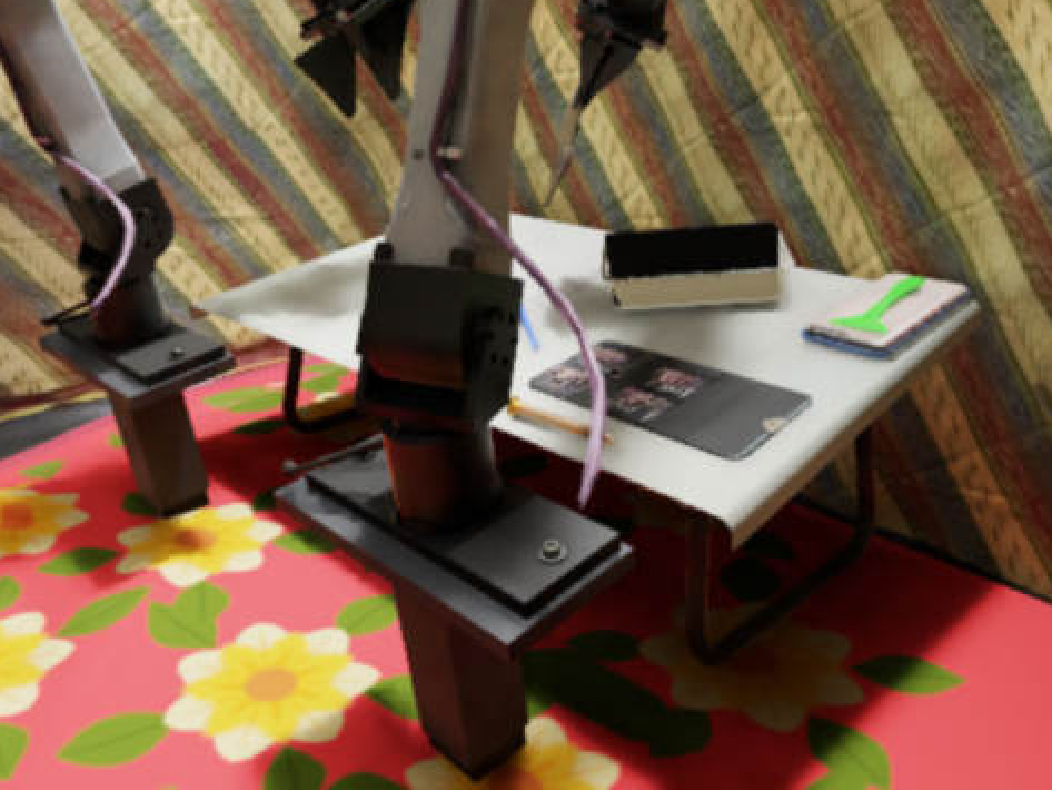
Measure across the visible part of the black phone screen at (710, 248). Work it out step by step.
Actual size ~ 15.1 cm
Opposite edges: (607, 255), (777, 244)
Size in the image = sqrt((777 - 607)**2 + (255 - 244)**2) = 170 px
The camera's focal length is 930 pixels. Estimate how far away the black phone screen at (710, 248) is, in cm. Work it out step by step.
Depth = focal length * actual size / size in the image = 930 * 15.1 / 170 = 82.6 cm
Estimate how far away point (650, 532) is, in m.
0.912
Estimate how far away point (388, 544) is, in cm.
54.6
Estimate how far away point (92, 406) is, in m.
1.183
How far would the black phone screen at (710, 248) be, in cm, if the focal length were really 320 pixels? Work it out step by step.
Depth = focal length * actual size / size in the image = 320 * 15.1 / 170 = 28.4 cm
